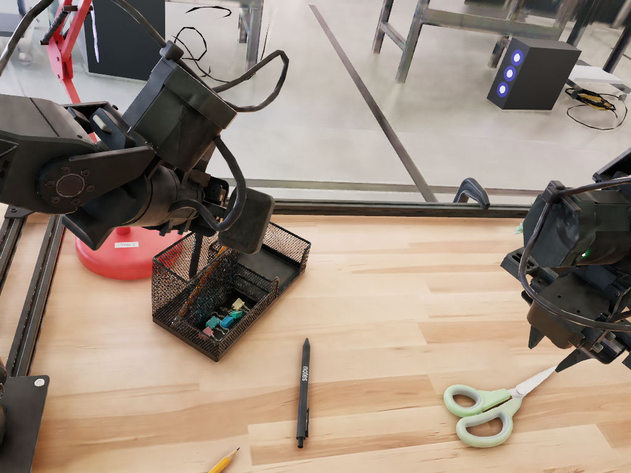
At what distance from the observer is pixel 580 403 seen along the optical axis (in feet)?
2.065

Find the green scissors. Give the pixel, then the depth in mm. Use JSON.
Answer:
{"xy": [521, 390], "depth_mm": 617}

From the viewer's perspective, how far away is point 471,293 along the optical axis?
0.754 metres

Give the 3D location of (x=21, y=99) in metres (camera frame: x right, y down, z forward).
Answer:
(-0.193, -0.090, 0.326)

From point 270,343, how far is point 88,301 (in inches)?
9.01

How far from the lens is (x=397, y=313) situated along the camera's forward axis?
0.692 meters

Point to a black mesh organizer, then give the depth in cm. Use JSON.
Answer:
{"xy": [268, 271], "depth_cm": 70.6}

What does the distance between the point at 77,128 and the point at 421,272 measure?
561 millimetres

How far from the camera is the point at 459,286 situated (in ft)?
2.502

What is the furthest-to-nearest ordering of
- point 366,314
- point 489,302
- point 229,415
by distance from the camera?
point 489,302, point 366,314, point 229,415

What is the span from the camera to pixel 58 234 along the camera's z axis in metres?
0.661

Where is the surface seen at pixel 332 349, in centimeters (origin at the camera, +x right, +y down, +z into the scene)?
(2.1, 14.2, 62.3)

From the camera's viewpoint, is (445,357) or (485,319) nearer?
(445,357)

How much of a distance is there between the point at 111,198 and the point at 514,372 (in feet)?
1.769

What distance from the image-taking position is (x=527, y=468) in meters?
0.546

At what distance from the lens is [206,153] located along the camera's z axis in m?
0.461

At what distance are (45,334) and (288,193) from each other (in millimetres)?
1796

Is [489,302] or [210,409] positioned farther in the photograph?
[489,302]

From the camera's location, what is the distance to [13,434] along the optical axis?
0.450 m
